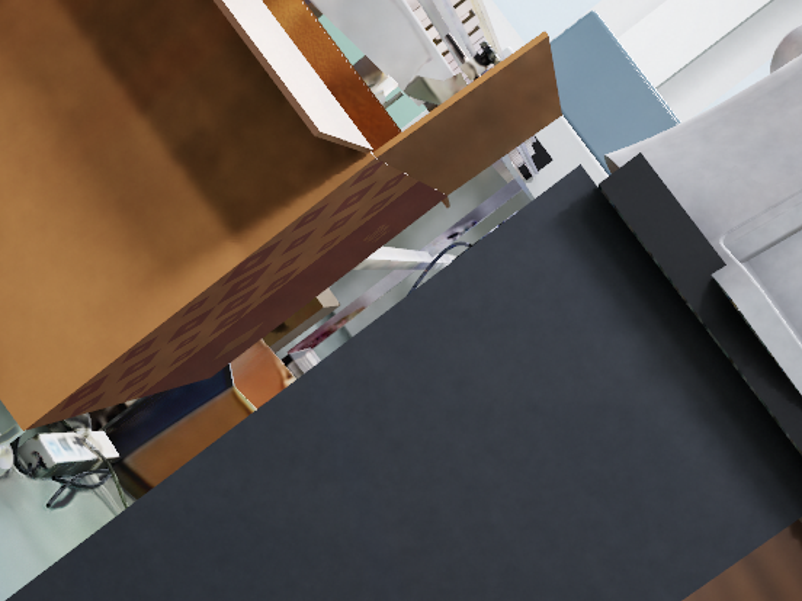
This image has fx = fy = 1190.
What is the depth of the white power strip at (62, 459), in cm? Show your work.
Physical size ≈ 6.7 cm
Edges: (59, 432), (64, 474)
Size in pixels = √((64 - 59)² + (474 - 432)²) = 42 px
Distance = focal length · physical size / size in pixels = 1190 · 6.7 / 42 = 189.8 cm
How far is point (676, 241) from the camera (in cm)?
38.9
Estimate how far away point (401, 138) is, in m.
0.68
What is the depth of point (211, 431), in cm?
208.0
